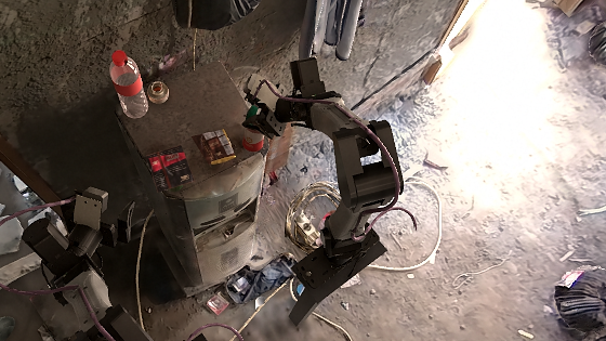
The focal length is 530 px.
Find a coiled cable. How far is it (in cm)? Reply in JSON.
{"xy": [290, 214], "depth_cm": 239.2}
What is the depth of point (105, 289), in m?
0.917
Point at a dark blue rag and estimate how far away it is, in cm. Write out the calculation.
Position in the image: (267, 279)
Opposite edges: (227, 293), (296, 259)
Size in pixels = sqrt((296 - 227)**2 + (293 - 259)**2) = 77 px
Real size ~ 33.7 cm
Distance from the camera = focal length * real size / size in pixels = 530 * 33.7 / 77 = 232.0 cm
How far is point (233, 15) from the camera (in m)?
1.259
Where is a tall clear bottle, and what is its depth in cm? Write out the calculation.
Position in the image: (131, 101)
Opposite edges: (116, 92), (142, 84)
Size in pixels = sqrt((142 - 116)**2 + (92 - 84)**2) = 27 px
Real size ~ 6.4 cm
Distance from the camera = focal length * real size / size in pixels = 530 * 6.4 / 27 = 125.6 cm
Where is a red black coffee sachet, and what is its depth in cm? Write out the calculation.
Position in the image: (168, 173)
Opposite edges: (151, 174), (188, 162)
Size in pixels = sqrt((188 - 151)**2 + (174 - 162)**2) = 39 px
Real size ~ 8.8 cm
Distance from the camera = focal length * real size / size in pixels = 530 * 8.8 / 39 = 119.6 cm
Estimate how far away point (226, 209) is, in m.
1.454
